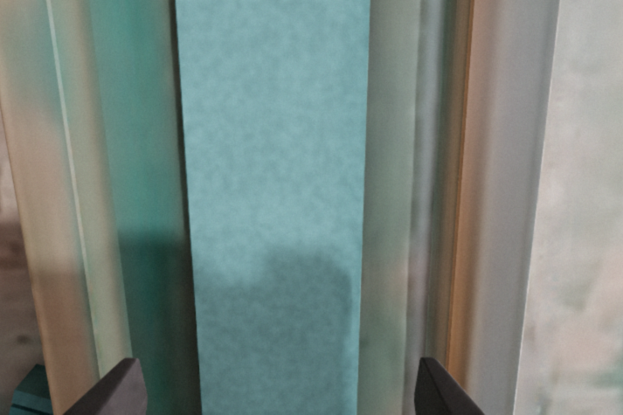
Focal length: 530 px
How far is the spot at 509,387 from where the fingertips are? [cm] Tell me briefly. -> About 8.1 cm from the spot at 509,387.
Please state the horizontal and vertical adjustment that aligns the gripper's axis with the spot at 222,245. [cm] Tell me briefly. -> Jog 1.9 cm to the left and 0.3 cm up.
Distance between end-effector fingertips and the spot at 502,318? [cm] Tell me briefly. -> Looks like 7.2 cm.
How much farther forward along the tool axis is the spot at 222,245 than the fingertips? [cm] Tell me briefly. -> Estimated 4.5 cm.
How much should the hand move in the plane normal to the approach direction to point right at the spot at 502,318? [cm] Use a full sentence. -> The gripper should go 6.2 cm to the right and 1.4 cm down.
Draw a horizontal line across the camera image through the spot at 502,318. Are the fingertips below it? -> Yes.
